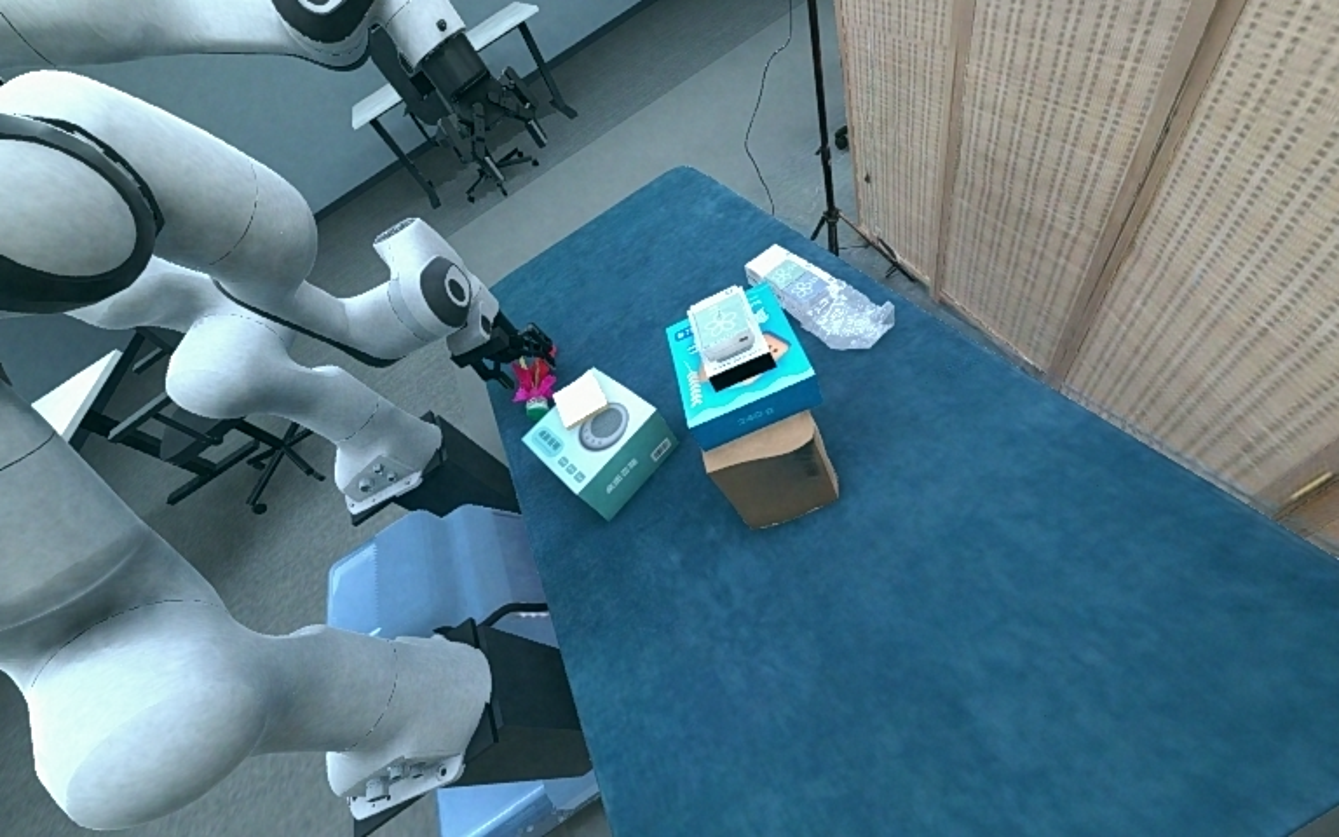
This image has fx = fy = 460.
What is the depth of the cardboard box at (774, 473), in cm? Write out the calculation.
Real span: about 12.1 cm
Edges: (723, 493), (826, 454)
Span in pixels = sqrt((826 - 723)^2 + (493 - 454)^2) = 110 px
Depth = focal length * real span / span in pixels = 460 * 12.1 / 110 = 50.6 cm
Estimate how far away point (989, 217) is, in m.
1.189
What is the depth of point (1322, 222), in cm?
57.9
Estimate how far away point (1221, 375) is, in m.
0.762
